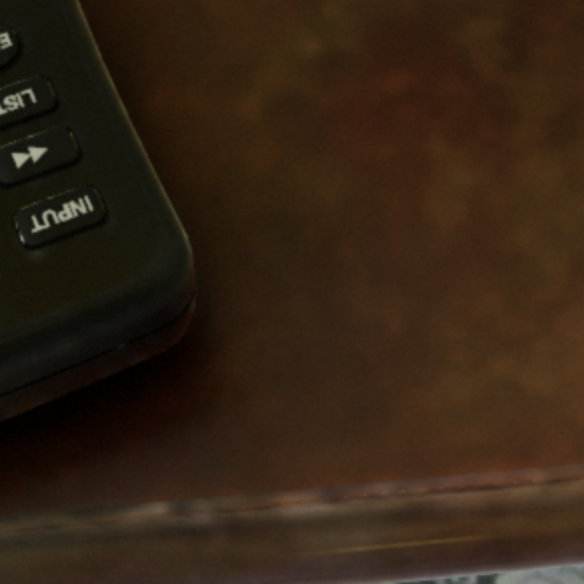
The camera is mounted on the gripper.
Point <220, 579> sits 13.3 cm from the camera.
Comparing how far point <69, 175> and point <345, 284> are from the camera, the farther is point <345, 284>.
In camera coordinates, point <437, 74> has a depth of 15.9 cm.
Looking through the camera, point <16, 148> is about 12.3 cm away.
